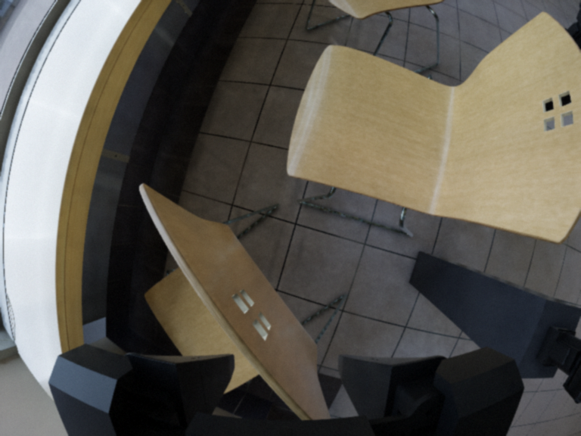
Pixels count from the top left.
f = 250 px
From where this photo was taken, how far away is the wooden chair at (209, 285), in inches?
About 9.0 in.

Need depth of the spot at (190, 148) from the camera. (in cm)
About 115.2 cm.

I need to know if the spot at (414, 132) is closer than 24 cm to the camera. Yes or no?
No.

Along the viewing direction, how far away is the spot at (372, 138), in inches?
About 22.1 in.

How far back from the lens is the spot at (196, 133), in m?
About 1.147 m.

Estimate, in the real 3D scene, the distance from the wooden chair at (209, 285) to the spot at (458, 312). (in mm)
About 591 mm.

